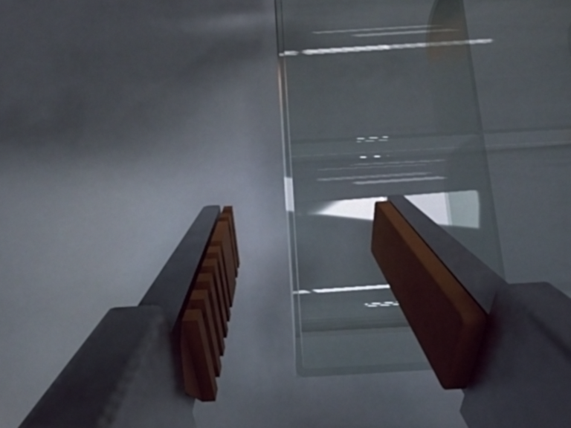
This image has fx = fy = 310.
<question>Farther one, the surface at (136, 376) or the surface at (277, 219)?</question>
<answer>surface at (277, 219)</answer>
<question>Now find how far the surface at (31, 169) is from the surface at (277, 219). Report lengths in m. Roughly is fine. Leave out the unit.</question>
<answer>0.10</answer>
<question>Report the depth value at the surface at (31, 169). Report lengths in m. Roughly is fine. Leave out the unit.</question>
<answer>0.12</answer>
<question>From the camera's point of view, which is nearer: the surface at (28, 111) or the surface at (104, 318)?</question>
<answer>surface at (104, 318)</answer>
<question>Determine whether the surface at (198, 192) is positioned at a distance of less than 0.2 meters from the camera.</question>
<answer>Yes.</answer>
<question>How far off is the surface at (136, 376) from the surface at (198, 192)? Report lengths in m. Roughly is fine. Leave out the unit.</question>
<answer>0.10</answer>
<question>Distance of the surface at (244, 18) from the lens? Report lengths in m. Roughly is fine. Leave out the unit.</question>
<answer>0.13</answer>
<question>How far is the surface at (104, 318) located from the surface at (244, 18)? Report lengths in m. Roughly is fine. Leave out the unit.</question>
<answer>0.13</answer>
